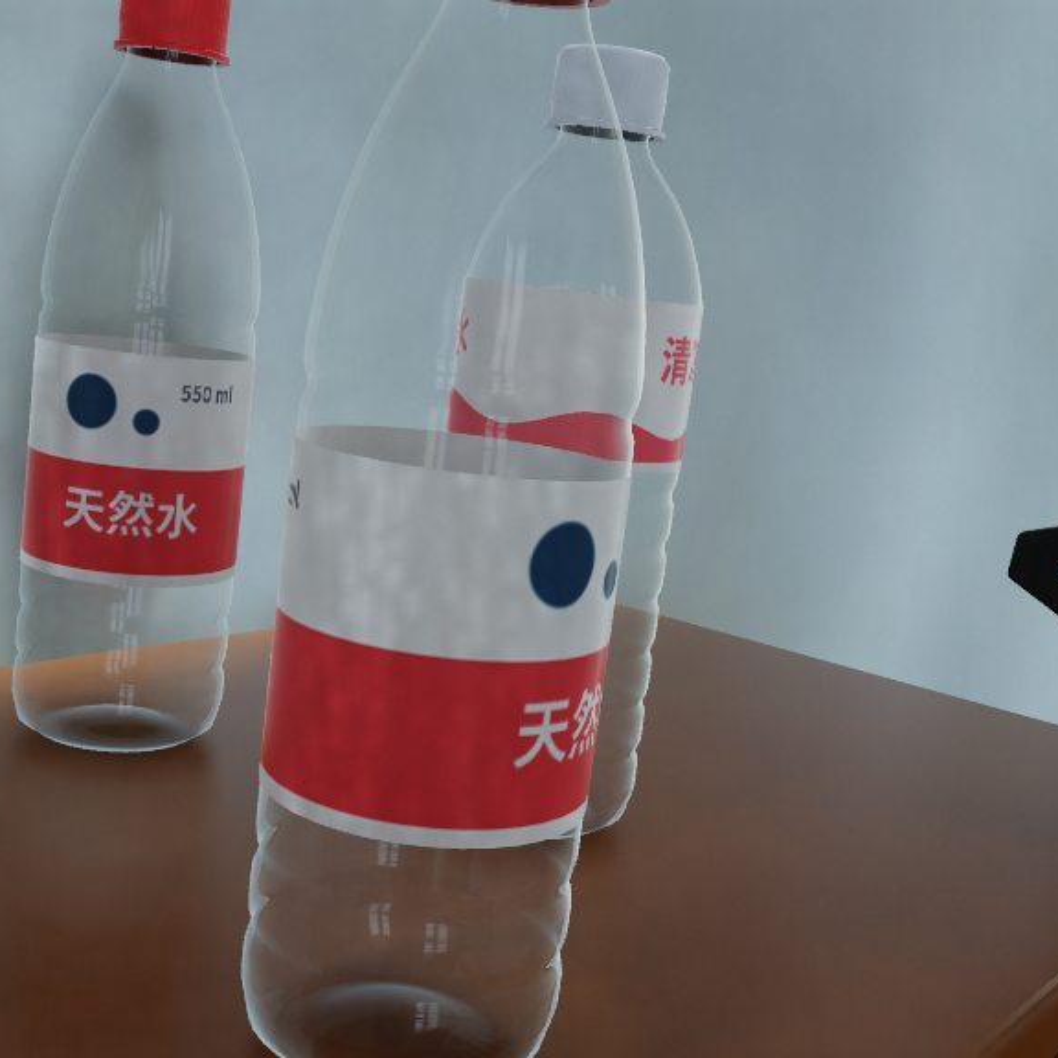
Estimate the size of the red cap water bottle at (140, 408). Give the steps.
Real size ≈ 20.0 cm
Edges: (114, 750), (168, 49)
Size in pixels = √((168 − 114)² + (750 − 49)²) = 703 px
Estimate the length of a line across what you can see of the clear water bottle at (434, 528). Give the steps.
Real size ≈ 6.1 cm
Edges: (284, 511), (622, 550)
Size in pixels = √((622 − 284)² + (550 − 511)²) = 340 px
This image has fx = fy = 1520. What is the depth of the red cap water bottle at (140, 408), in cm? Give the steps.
Distance = focal length × real size ÷ size in pixels = 1520 × 20.0 ÷ 703 = 43.2 cm
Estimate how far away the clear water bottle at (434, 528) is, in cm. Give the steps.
Distance = focal length × real size ÷ size in pixels = 1520 × 6.1 ÷ 340 = 27.3 cm
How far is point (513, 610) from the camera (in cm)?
26.1
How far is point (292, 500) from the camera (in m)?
0.28
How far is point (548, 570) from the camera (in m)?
0.26
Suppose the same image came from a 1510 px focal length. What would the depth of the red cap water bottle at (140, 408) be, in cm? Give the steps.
Distance = focal length × real size ÷ size in pixels = 1510 × 20.0 ÷ 703 = 43.0 cm
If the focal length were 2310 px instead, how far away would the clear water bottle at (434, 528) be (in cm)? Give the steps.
Distance = focal length × real size ÷ size in pixels = 2310 × 6.1 ÷ 340 = 41.4 cm
